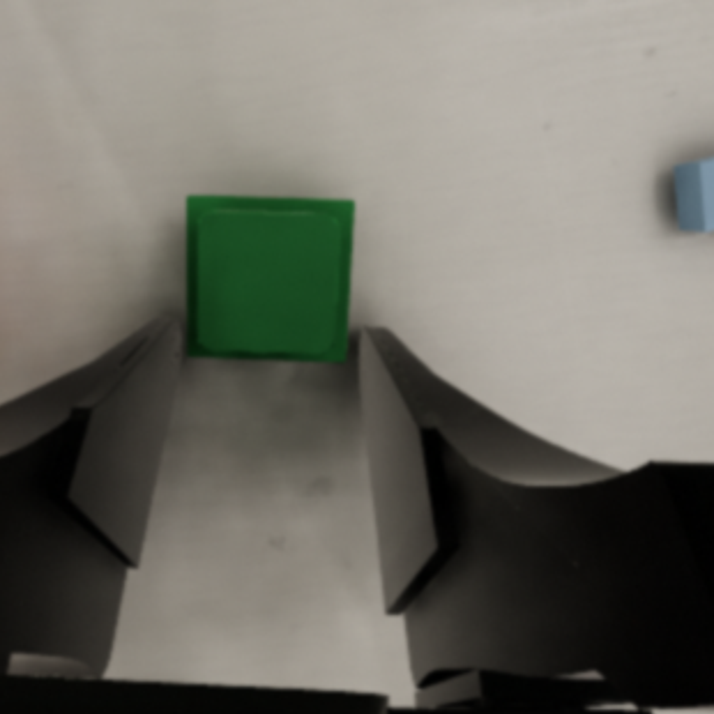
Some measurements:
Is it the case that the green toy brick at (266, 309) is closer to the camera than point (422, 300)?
yes

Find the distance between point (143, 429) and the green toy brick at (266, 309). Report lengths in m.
0.04 meters

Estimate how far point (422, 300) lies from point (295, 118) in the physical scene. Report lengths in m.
0.06 meters

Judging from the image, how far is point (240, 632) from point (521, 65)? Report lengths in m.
0.17 meters

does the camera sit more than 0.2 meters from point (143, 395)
no

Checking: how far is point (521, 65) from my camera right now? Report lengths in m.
0.14 meters

